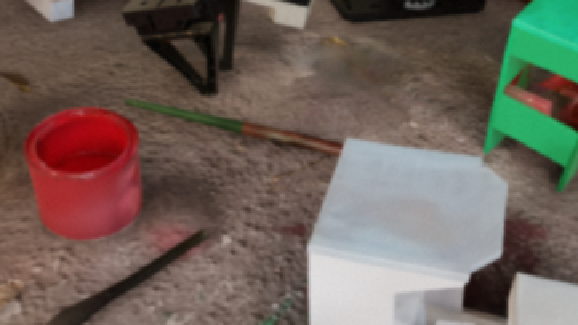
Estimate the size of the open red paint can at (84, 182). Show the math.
Real size: about 10.3 cm
Opposite edges: (78, 107), (89, 241)
Size in the image = sqrt((89 - 78)^2 + (241 - 107)^2) = 134 px
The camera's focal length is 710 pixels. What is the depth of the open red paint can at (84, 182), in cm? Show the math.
Depth = focal length * real size / size in the image = 710 * 10.3 / 134 = 54.6 cm
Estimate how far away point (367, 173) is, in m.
0.39
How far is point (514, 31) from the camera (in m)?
0.59
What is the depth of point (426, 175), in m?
0.39
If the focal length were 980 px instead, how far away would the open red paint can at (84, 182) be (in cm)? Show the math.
Depth = focal length * real size / size in the image = 980 * 10.3 / 134 = 75.3 cm
